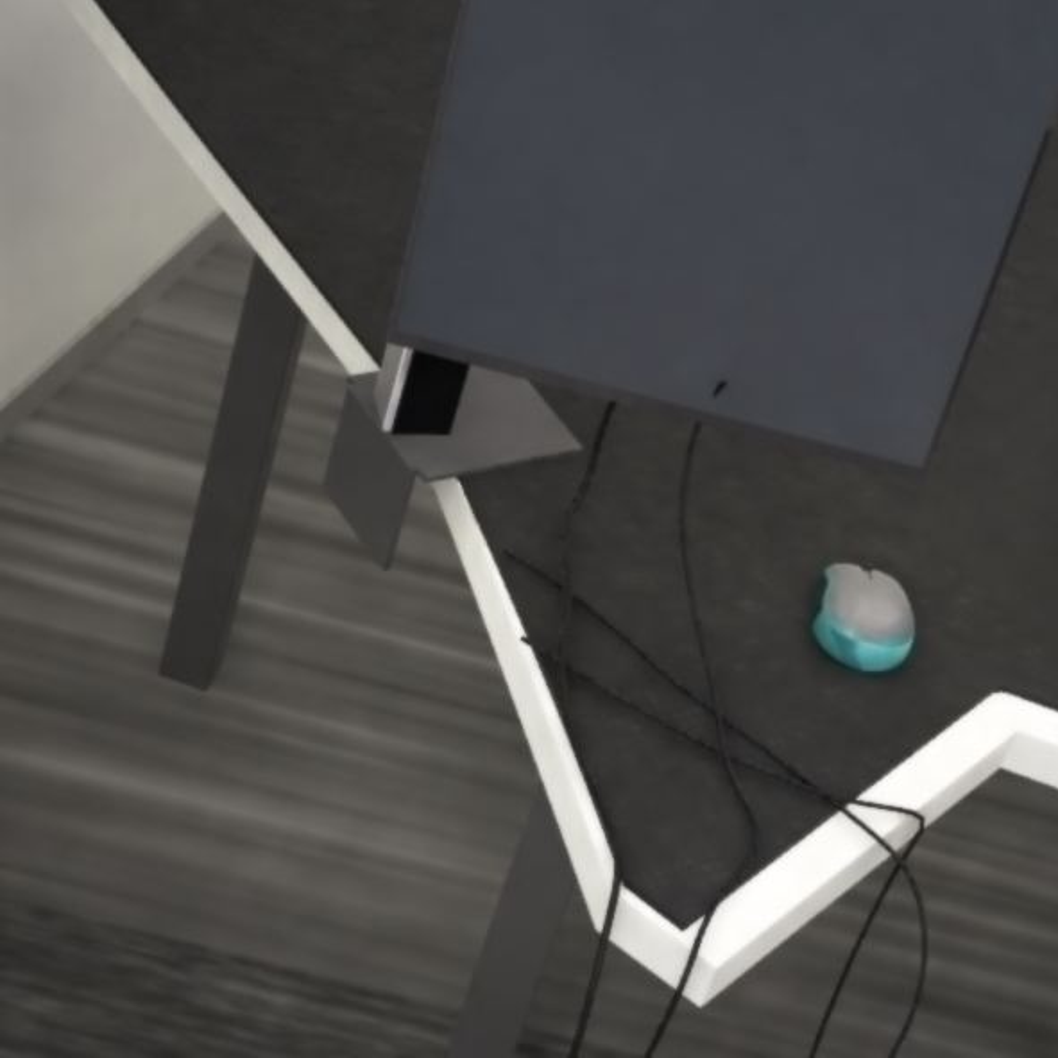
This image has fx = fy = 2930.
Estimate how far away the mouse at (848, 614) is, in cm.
189.6
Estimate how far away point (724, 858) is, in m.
1.71
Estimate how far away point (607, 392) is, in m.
1.83
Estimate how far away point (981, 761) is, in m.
1.86
